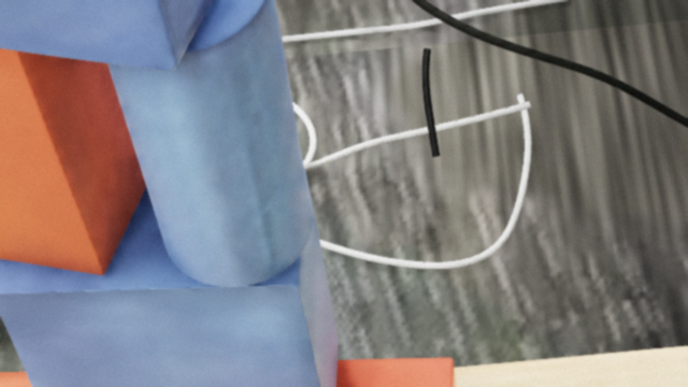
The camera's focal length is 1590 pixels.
**How far from the camera would you say the spot at (598, 9) is, in m?**
1.95 m.

**need distance the spot at (203, 286) to the spot at (292, 30)
Report lengths in m.**
1.63 m.

**In this picture, how far from the camera is the spot at (684, 342), in m?**
1.62 m.

